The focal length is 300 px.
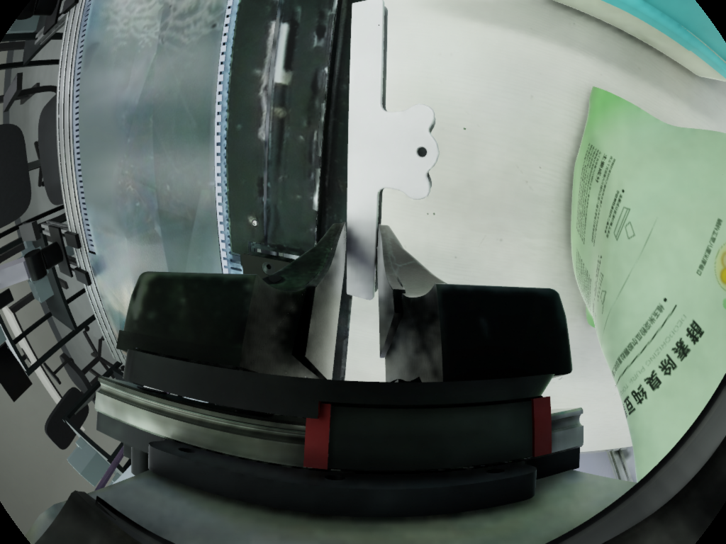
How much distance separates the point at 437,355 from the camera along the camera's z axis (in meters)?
0.04

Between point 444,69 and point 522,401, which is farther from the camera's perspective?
point 444,69

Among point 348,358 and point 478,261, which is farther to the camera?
point 348,358

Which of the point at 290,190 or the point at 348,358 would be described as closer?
the point at 290,190

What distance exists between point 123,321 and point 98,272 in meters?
0.12

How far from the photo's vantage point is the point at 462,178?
26.4 centimetres

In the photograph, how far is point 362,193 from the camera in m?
0.14

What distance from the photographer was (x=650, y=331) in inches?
4.62

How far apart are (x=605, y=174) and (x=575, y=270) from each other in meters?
0.11

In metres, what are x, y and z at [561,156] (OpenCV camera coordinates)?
(0.197, -0.114, 0.231)

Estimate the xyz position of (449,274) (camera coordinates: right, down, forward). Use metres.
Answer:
(0.094, 0.003, 0.310)

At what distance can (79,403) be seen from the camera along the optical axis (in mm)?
847

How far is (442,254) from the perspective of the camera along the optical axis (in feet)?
0.99

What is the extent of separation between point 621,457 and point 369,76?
880 millimetres

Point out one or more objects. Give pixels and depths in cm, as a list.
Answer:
- clip [406, 143]: 11.8 cm

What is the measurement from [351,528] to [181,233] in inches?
16.36

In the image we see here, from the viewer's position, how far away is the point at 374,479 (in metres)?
0.03

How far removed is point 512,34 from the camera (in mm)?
190
